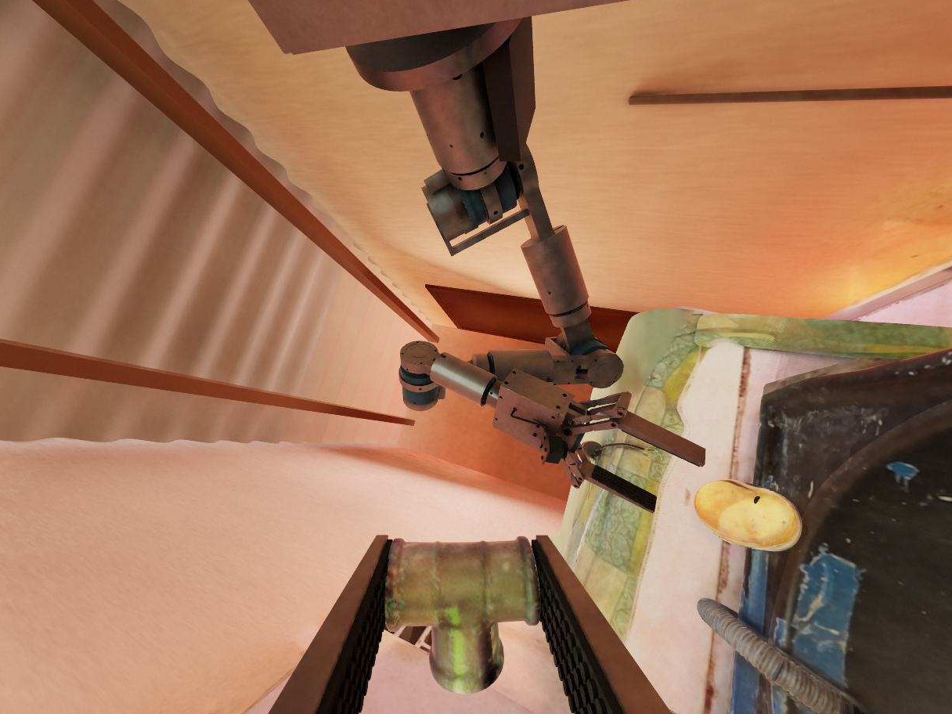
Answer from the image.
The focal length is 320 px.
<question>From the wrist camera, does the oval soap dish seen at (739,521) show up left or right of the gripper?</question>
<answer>right</answer>
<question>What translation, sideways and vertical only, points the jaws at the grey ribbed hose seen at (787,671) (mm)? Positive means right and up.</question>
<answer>(+293, -193)</answer>
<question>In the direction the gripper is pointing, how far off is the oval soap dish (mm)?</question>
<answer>254</answer>
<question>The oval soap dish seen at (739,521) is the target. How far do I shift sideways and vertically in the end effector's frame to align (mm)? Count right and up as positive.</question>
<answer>(+331, -100)</answer>
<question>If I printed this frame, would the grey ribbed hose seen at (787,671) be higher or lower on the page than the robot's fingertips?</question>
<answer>lower</answer>
